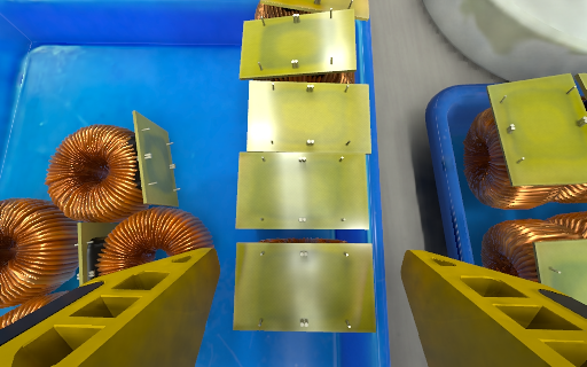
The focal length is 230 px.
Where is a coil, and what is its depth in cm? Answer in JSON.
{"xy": [303, 282], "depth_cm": 8.4}
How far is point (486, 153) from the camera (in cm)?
13.2
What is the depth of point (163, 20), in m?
0.151
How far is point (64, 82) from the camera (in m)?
0.158
